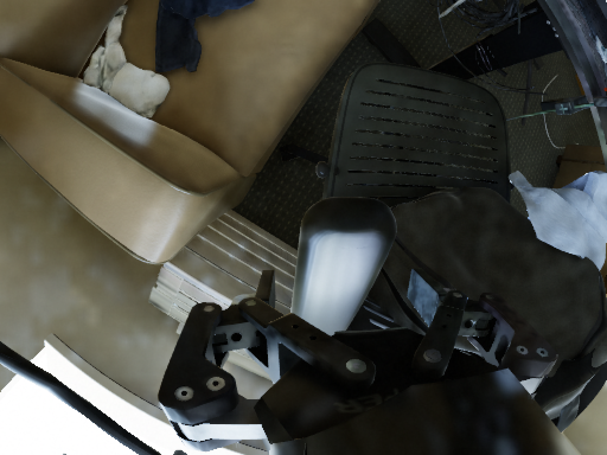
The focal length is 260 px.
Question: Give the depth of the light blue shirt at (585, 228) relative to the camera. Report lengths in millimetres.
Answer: ~267 mm.

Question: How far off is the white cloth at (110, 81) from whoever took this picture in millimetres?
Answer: ~396 mm.

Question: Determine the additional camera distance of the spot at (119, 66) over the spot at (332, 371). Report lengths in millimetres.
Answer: ~320 mm.

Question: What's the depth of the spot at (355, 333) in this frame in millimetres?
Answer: ~95 mm.

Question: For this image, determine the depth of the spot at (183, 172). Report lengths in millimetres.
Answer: ~277 mm.

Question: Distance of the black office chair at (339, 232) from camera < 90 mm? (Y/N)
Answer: N.

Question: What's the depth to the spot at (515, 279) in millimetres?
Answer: ~323 mm.

